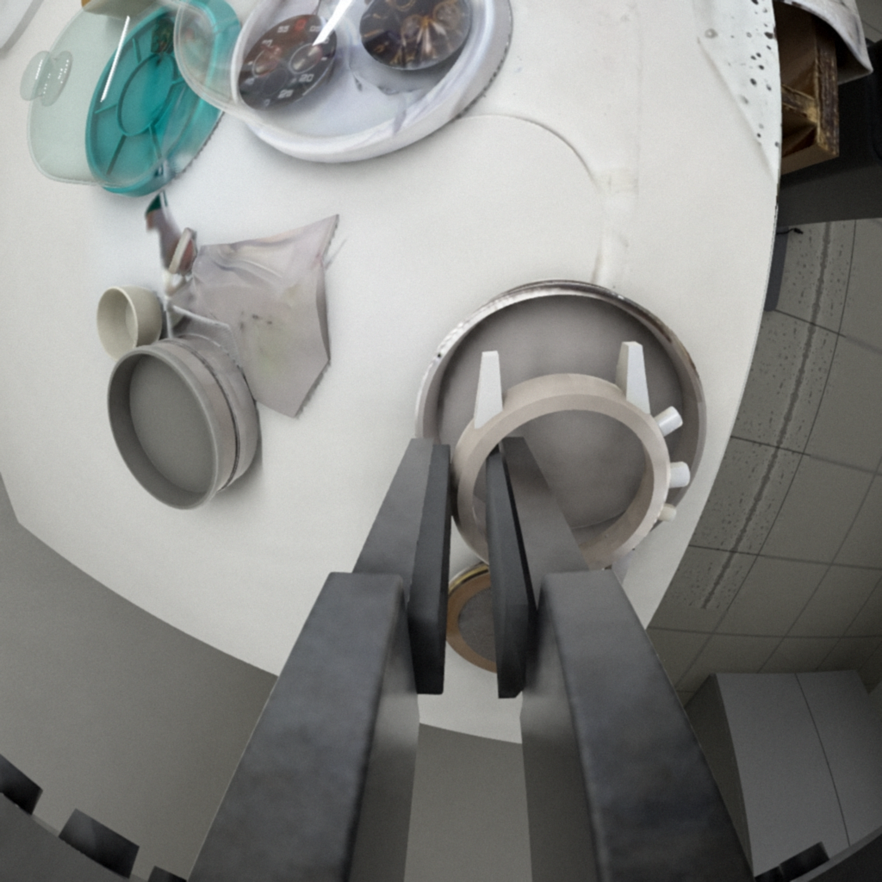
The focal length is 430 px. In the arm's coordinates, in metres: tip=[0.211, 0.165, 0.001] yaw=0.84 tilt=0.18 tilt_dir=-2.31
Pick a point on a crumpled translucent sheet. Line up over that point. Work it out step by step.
Crumpled translucent sheet: at (262, 310)
Going straight down, the gripper lands at: (489, 419)
Offset right in the image ≈ -0.078 m
Offset up in the image ≈ 0.029 m
Image right, in the arm's axes = (cos(yaw), sin(yaw)) = (cos(0.84), sin(0.84)) = (0.667, 0.745)
Image up, in the arm's axes = (-sin(yaw), cos(yaw)) = (-0.745, 0.667)
Move = offset right * image right + offset up * image up = -0.078 * (0.667, 0.745) + 0.029 * (-0.745, 0.667) = (-0.074, -0.039) m
Goal = tip + move = (0.211, 0.165) + (-0.074, -0.039) = (0.137, 0.126) m
Distance to move = sqrt((-0.074)^2 + (-0.039)^2) = 0.084 m
Lined up before moving (within 0.02 m)? 0.084 >= 0.02, so no
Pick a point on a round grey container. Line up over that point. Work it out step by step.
Round grey container: at (177, 397)
Going straight down, the gripper lands at: (489, 419)
Offset right in the image ≈ -0.122 m
Offset up in the image ≈ 0.000 m
Image right, in the arm's axes = (cos(yaw), sin(yaw)) = (cos(0.84), sin(0.84)) = (0.667, 0.745)
Image up, in the arm's axes = (-sin(yaw), cos(yaw)) = (-0.745, 0.667)
Move = offset right * image right + offset up * image up = -0.122 * (0.667, 0.745) + 0.000 * (-0.745, 0.667) = (-0.081, -0.091) m
Goal = tip + move = (0.211, 0.165) + (-0.081, -0.091) = (0.130, 0.074) m
Distance to move = sqrt((-0.081)^2 + (-0.091)^2) = 0.122 m
Lined up before moving (within 0.02 m)? 0.122 >= 0.02, so no
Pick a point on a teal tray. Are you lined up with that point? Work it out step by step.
Teal tray: at (206, 121)
Going straight down, the gripper lands at: (489, 419)
Offset right in the image ≈ -0.105 m
Offset up in the image ≈ 0.108 m
Image right, in the arm's axes = (cos(yaw), sin(yaw)) = (cos(0.84), sin(0.84)) = (0.667, 0.745)
Image up, in the arm's axes = (-sin(yaw), cos(yaw)) = (-0.745, 0.667)
Move = offset right * image right + offset up * image up = -0.105 * (0.667, 0.745) + 0.108 * (-0.745, 0.667) = (-0.150, -0.006) m
Goal = tip + move = (0.211, 0.165) + (-0.150, -0.006) = (0.061, 0.159) m
Distance to move = sqrt((-0.150)^2 + (-0.006)^2) = 0.150 m
Lined up (within 0.02 m)? 0.150 >= 0.02, so no
